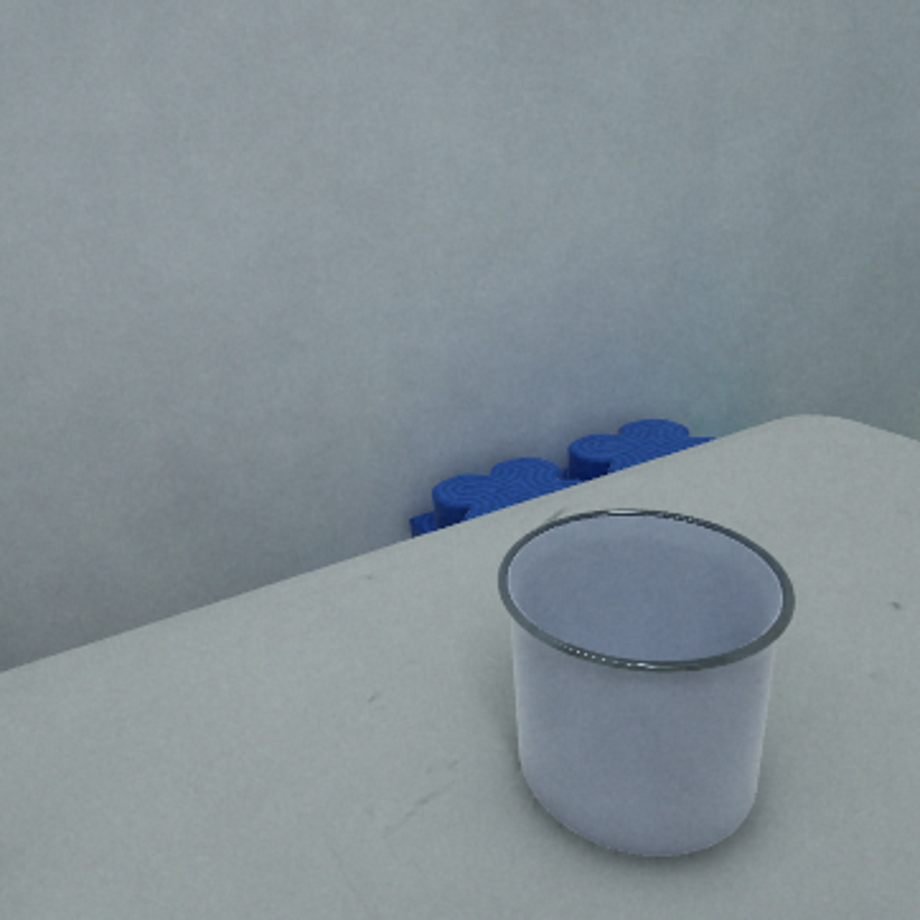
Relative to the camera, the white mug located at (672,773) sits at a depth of 10.6 inches.
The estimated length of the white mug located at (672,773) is 5.5 inches.
